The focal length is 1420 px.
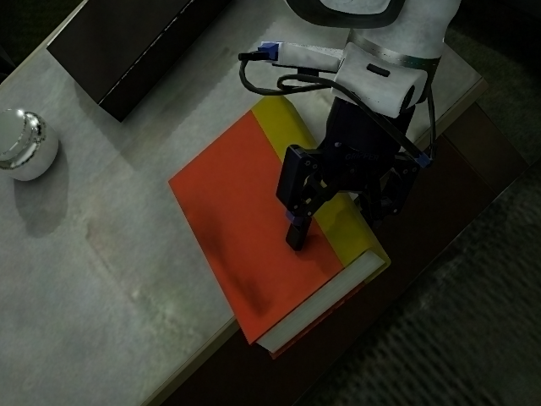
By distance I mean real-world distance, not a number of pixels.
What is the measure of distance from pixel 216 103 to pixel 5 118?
0.886 ft

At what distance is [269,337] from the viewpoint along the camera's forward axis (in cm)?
137.2

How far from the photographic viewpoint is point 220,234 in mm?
1443

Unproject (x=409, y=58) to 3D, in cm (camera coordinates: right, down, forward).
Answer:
(12.4, -12.9, 127.2)

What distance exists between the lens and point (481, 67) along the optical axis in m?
2.00

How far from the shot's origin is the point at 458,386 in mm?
1296

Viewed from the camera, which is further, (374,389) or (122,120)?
(122,120)

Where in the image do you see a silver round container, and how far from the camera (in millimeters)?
[46, 140], 1677 millimeters

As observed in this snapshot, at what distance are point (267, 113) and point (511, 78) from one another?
59.3cm

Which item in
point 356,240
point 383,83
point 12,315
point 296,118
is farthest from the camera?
point 12,315

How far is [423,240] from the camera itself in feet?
5.53

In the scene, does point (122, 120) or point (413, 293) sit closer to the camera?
point (413, 293)

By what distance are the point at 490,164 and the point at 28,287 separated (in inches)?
21.29

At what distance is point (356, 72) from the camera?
1255 millimetres

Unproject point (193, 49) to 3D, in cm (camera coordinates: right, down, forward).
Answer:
(-9.0, -17.9, 165.6)

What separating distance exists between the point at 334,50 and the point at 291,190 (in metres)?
0.15

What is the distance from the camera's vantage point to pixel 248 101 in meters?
1.57

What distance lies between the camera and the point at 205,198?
4.844ft
